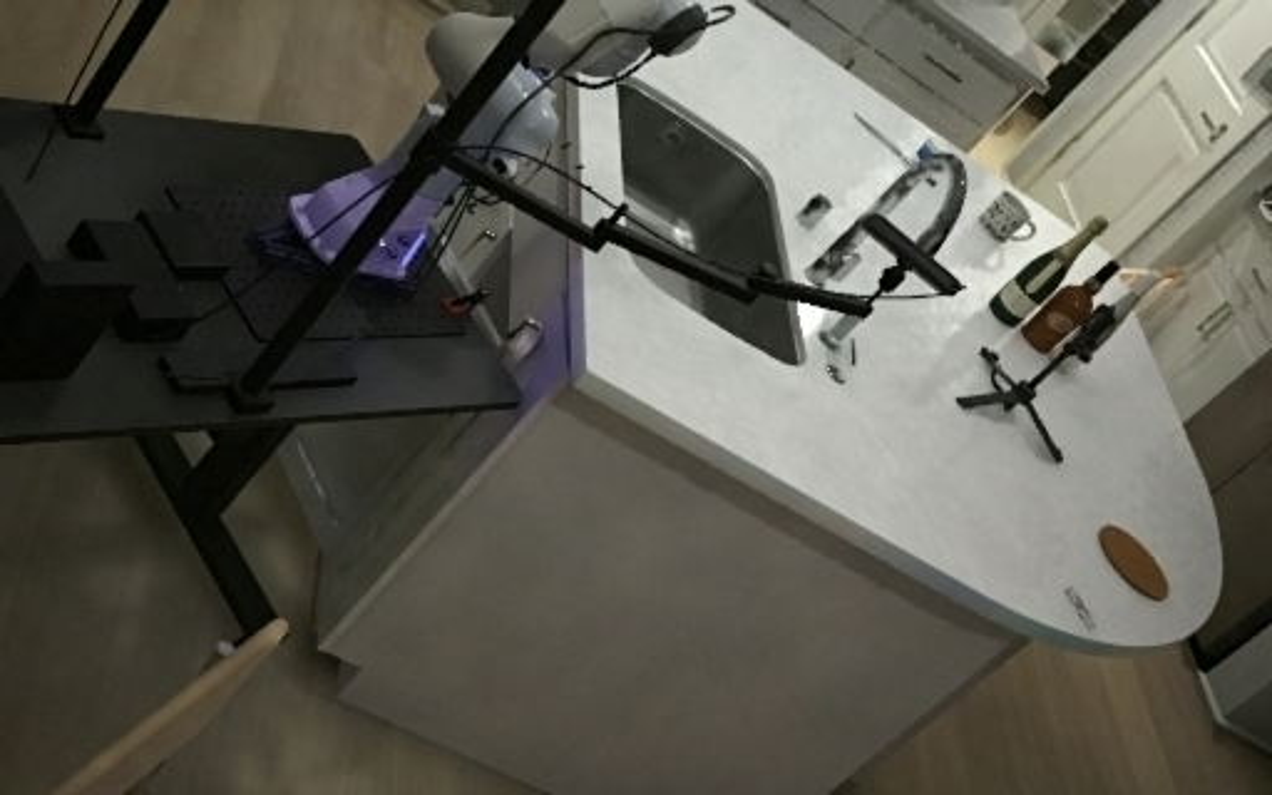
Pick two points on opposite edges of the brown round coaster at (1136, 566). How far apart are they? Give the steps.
Real size ≈ 17.8 cm
Opposite edges: (1100, 530), (1166, 596)
Size in the image = √((1166 - 1100)² + (596 - 530)²) = 93 px
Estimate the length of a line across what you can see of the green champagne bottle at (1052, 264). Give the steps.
Real size ≈ 31.6 cm
Opposite edges: (998, 319), (1101, 216)
Size in the image = √((1101 - 998)² + (319 - 216)²) = 146 px
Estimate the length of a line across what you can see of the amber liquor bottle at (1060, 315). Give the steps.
Real size ≈ 26.2 cm
Opposite edges: (1031, 345), (1115, 261)
Size in the image = √((1115 - 1031)² + (345 - 261)²) = 119 px
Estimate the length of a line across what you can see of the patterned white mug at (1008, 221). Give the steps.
Real size ≈ 13.2 cm
Opposite edges: (990, 203), (1027, 240)
Size in the image = √((1027 - 990)² + (240 - 203)²) = 52 px
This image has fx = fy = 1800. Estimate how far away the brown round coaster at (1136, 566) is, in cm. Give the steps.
Depth = focal length · real size / size in the image = 1800 · 17.8 / 93 = 344.5 cm
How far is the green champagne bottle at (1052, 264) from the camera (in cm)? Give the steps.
Depth = focal length · real size / size in the image = 1800 · 31.6 / 146 = 389.6 cm
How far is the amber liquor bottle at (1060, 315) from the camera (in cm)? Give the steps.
Depth = focal length · real size / size in the image = 1800 · 26.2 / 119 = 396.3 cm
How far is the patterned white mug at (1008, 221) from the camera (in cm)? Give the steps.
Depth = focal length · real size / size in the image = 1800 · 13.2 / 52 = 456.9 cm
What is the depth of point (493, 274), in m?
3.978
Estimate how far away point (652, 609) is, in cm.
318.5
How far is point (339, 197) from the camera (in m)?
2.741
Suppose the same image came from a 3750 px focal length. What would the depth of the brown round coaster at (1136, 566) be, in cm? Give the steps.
Depth = focal length · real size / size in the image = 3750 · 17.8 / 93 = 717.7 cm
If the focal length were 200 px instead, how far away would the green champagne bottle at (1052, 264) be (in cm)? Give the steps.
Depth = focal length · real size / size in the image = 200 · 31.6 / 146 = 43.3 cm
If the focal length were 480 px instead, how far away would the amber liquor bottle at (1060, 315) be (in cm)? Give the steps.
Depth = focal length · real size / size in the image = 480 · 26.2 / 119 = 105.7 cm
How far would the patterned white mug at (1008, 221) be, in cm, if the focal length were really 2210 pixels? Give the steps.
Depth = focal length · real size / size in the image = 2210 · 13.2 / 52 = 561.0 cm
